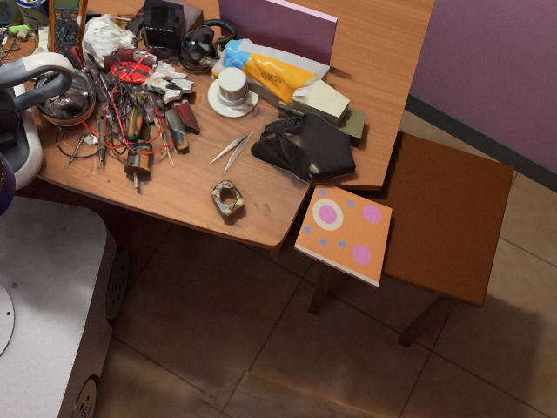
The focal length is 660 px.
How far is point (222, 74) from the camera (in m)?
1.252
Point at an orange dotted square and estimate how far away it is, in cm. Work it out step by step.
Location: (357, 227)
Opposite edges: (304, 217), (385, 248)
Apparent size = sqrt((385 - 304)^2 + (248 - 217)^2) = 87 px
True size: about 16.0 cm
Depth = focal length * true size / apparent size = 660 * 16.0 / 87 = 121.4 cm
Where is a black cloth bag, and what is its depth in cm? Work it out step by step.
Location: (291, 138)
Opposite edges: (265, 126), (355, 169)
Apparent size = sqrt((355 - 265)^2 + (169 - 126)^2) = 100 px
True size: about 19.2 cm
Depth = focal length * true size / apparent size = 660 * 19.2 / 100 = 126.7 cm
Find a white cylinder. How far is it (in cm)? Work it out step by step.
Location: (224, 99)
Opposite edges: (218, 74), (243, 116)
Apparent size = sqrt((243 - 218)^2 + (116 - 74)^2) = 49 px
True size: about 9.4 cm
Depth = focal length * true size / apparent size = 660 * 9.4 / 49 = 126.6 cm
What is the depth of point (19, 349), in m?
1.460
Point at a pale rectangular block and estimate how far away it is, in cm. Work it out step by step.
Location: (334, 104)
Opposite edges: (295, 89), (347, 110)
Apparent size = sqrt((347 - 295)^2 + (110 - 89)^2) = 56 px
True size: about 10.6 cm
Depth = focal length * true size / apparent size = 660 * 10.6 / 56 = 124.9 cm
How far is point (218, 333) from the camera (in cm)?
180.1
